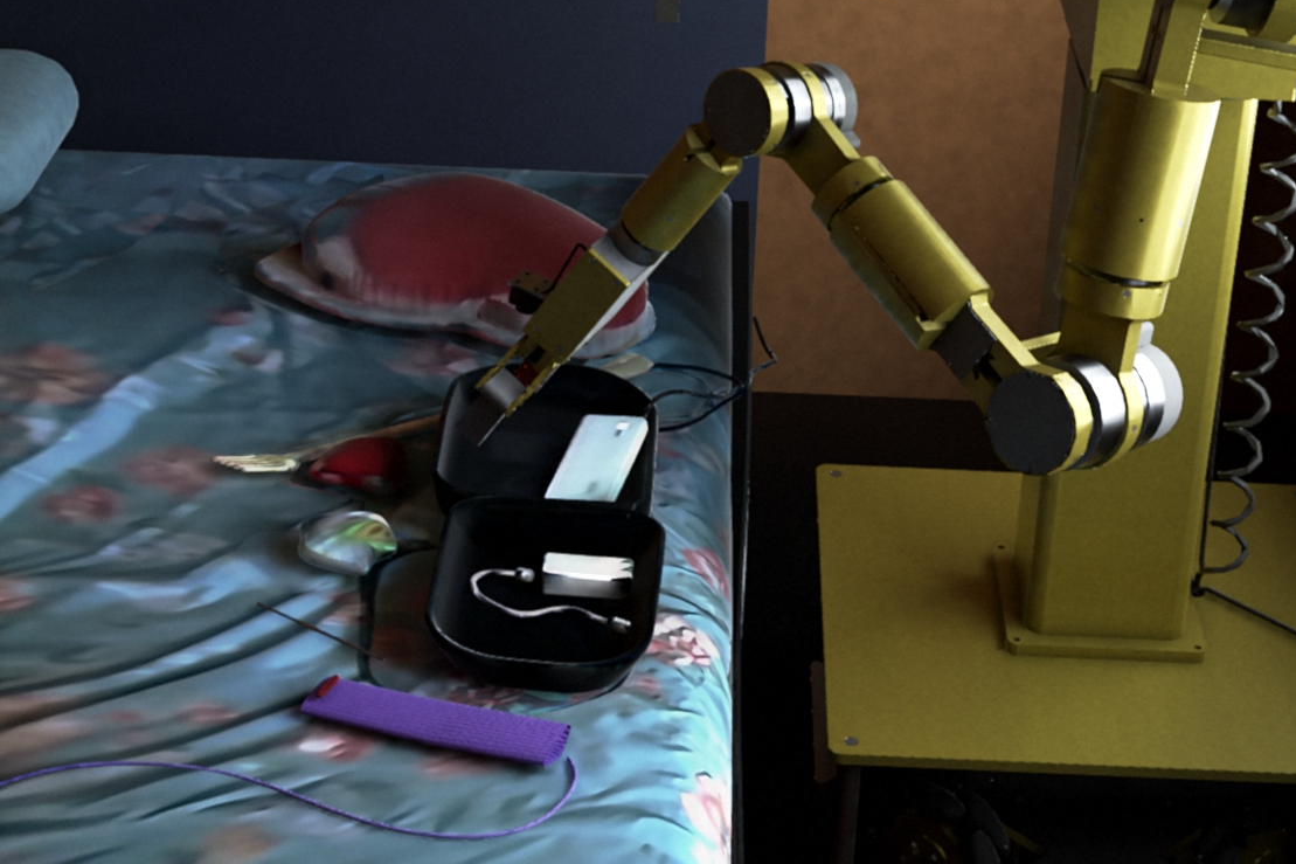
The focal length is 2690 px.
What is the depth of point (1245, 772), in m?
2.233
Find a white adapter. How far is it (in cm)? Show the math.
Location: (573, 582)
Opposite edges: (542, 573), (631, 579)
Size in the image = √((631 − 542)² + (579 − 573)²) = 89 px
Real size ≈ 7.4 cm
Distance = focal length × real size / size in the image = 2690 × 7.4 / 89 = 223.7 cm
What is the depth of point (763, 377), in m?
3.454
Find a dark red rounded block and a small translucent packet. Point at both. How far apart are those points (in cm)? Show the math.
Dark red rounded block: at (347, 467), depth ≈ 241.3 cm
Small translucent packet: at (331, 551), depth ≈ 227.4 cm
Offset across the image ≈ 6.3 cm
Depth offset = 241.3 − 227.4 = 13.9 cm
Total distance = √(offset across the image² + depth offset²) = √(6.3² + 13.9²) = 15.3 cm
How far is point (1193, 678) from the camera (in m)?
2.357
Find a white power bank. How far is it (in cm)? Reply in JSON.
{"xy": [590, 460], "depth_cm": 240.6}
